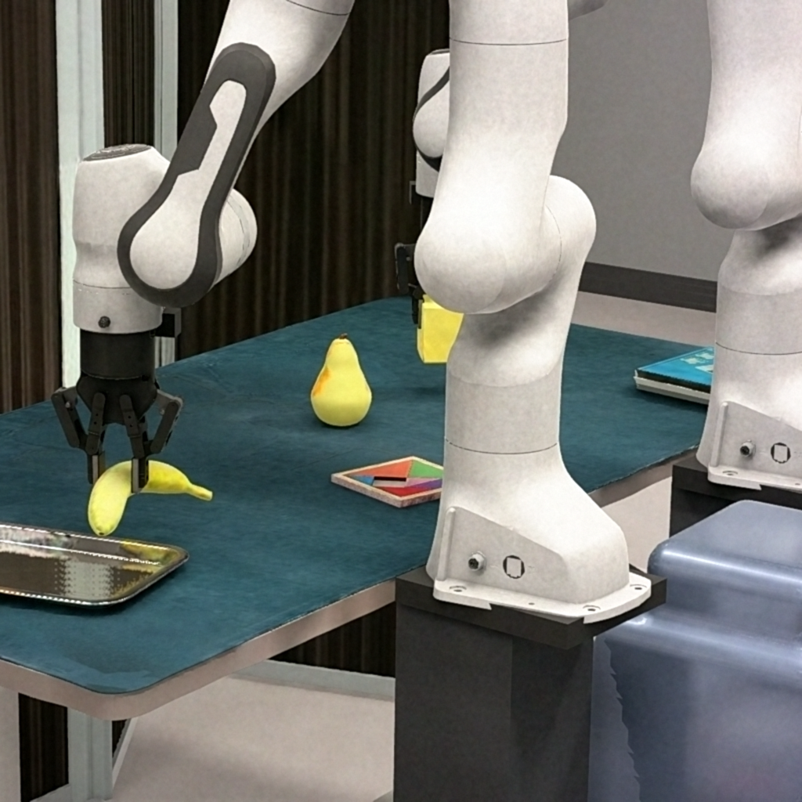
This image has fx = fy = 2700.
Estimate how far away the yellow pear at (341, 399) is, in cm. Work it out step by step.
True span ≈ 8.4 cm
Edges: (326, 358), (351, 424)
Span in the image = √((351 − 326)² + (424 − 358)²) = 71 px
Depth = focal length × true span / span in the image = 2700 × 8.4 / 71 = 319.4 cm
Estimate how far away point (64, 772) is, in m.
3.88
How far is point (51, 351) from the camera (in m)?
3.71
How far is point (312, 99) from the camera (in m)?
4.13
